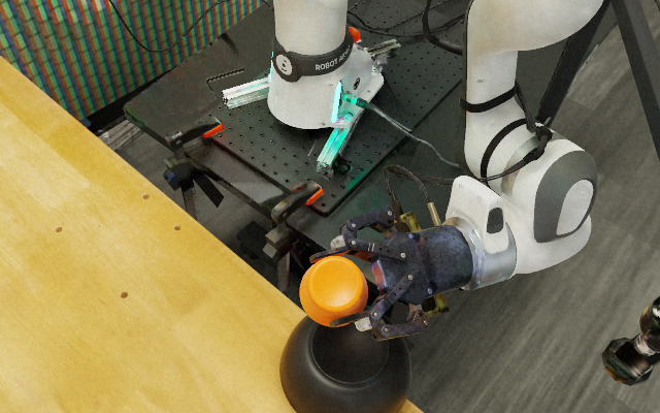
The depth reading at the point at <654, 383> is 154.1 cm.
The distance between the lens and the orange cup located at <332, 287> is 58.0 cm.
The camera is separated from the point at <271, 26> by 123.4 cm.
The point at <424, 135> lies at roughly 105.2 cm from the camera.
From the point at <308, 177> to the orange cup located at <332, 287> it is 39.9 cm.
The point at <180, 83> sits 110.5 cm from the camera.
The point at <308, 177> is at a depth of 95.6 cm.
